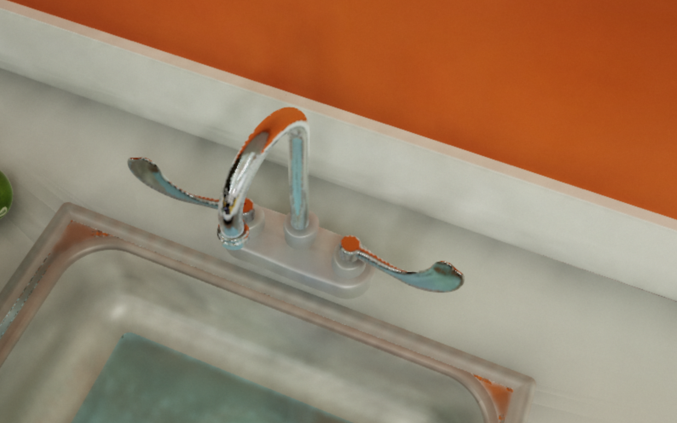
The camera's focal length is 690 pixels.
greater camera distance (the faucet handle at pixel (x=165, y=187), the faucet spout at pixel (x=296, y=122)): The faucet handle.
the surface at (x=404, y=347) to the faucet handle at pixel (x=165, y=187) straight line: 10.1 inches.
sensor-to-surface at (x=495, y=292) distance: 26.0 inches.
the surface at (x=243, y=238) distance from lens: 18.7 inches.
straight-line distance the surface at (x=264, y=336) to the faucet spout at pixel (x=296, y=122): 12.3 inches.
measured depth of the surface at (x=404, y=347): 24.6 inches.
